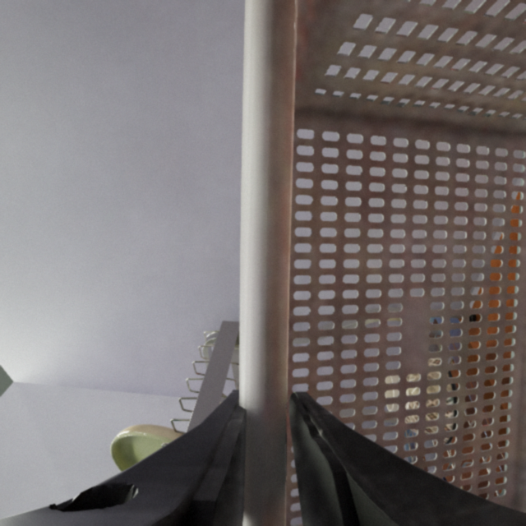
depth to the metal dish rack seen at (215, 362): 17.7 inches
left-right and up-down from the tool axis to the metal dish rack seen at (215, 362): Left by 2.6 inches / down by 10.3 inches
